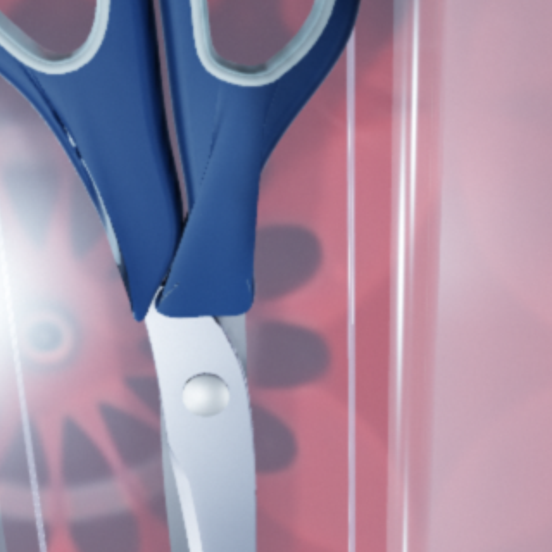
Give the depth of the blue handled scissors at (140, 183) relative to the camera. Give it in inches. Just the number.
6.4

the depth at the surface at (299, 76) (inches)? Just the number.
6.2

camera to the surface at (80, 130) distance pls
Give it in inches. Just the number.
6.3

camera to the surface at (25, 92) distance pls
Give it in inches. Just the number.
6.2

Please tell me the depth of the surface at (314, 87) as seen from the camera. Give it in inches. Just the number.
6.3

